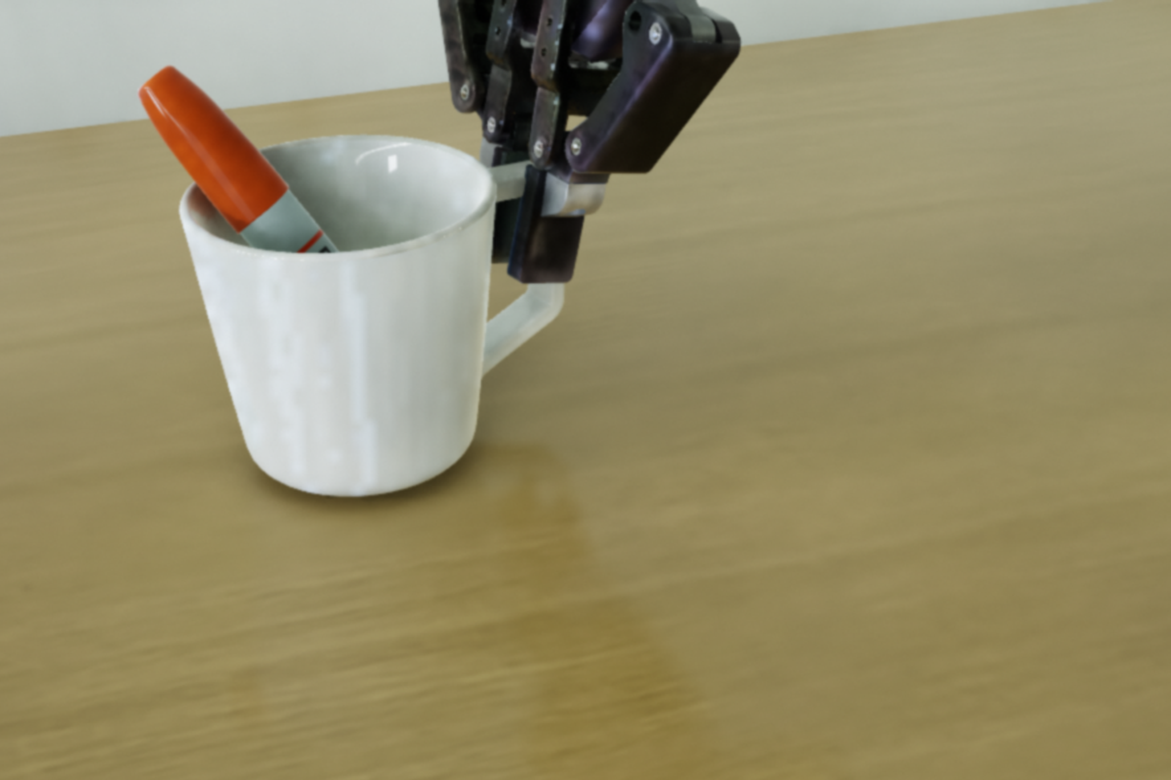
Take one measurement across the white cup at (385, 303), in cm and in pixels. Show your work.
Actual size ≈ 11.7 cm
Endpoints: (341, 135), (432, 477)
Size in the image = √((432 − 341)² + (477 − 135)²) = 354 px
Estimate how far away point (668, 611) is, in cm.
47.8
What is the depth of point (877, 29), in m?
0.915
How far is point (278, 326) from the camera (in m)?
0.487
